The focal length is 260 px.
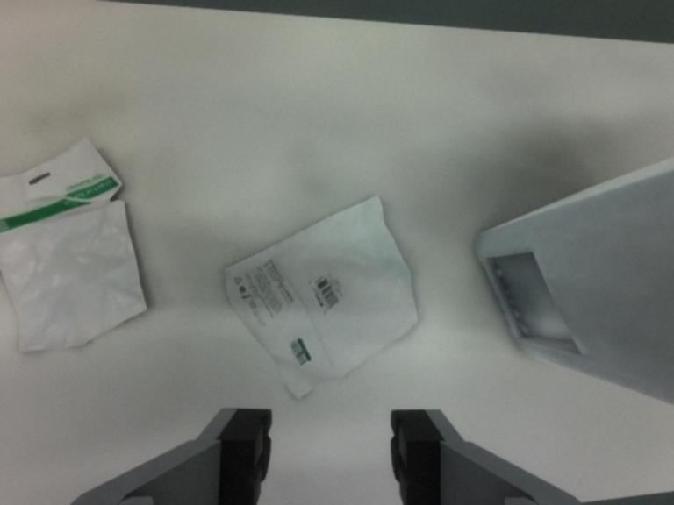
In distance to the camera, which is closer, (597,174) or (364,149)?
(364,149)

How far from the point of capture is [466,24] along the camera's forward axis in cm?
125.0

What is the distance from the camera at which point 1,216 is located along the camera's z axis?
0.259 meters

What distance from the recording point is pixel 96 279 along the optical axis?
25.8 centimetres

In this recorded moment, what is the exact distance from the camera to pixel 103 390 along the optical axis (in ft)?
0.846

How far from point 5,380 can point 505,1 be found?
2.100 m

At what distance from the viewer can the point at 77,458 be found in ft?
0.816

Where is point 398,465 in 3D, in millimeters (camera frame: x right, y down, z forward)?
(17, 60, 72)

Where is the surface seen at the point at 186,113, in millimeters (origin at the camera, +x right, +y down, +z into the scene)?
(-176, -163, 299)

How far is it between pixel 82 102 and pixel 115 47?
7.6 cm

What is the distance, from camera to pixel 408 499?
62mm

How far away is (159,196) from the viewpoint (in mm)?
285

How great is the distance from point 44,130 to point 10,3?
0.161 metres

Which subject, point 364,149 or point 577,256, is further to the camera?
point 364,149

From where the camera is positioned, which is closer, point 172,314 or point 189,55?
point 172,314

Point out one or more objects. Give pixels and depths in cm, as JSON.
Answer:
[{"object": "white plastic bag", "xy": [334, 296], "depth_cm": 27.6}]

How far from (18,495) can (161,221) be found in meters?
0.287

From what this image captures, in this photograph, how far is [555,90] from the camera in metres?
0.354
